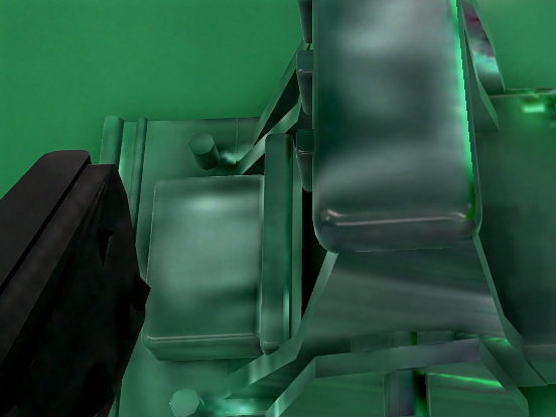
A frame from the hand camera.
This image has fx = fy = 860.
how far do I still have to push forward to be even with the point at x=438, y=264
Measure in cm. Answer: 0.6
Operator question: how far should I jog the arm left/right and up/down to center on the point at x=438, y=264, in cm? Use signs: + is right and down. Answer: +0.4, +0.7
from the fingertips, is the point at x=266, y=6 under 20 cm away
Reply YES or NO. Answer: YES
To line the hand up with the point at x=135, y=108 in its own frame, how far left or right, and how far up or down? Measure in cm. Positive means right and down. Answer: -4.1, +1.9
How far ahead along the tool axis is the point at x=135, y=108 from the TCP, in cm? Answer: 7.6
